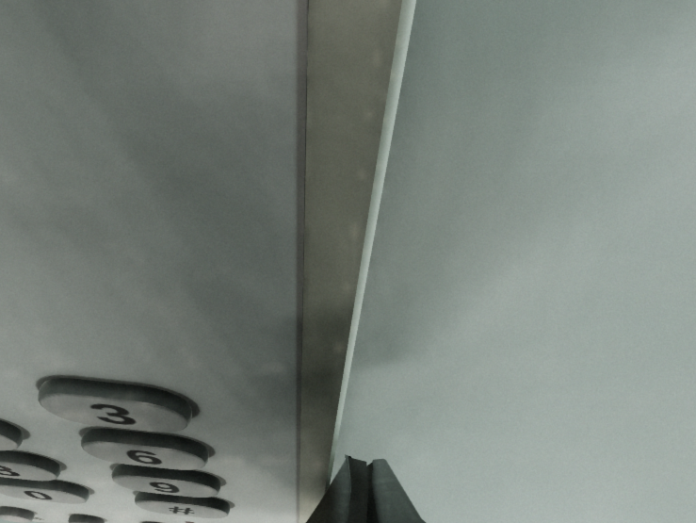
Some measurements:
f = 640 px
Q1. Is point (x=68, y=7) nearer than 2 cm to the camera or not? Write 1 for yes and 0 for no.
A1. 0

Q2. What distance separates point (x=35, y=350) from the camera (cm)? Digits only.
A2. 7.1

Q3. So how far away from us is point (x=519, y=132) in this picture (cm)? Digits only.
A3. 10.5

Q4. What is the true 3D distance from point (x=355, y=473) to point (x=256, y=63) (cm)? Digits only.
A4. 10.3

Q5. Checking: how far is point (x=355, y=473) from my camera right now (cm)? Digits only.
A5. 12.3

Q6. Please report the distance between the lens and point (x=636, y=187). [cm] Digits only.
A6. 11.1

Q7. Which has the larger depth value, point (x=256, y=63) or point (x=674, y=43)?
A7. point (x=674, y=43)

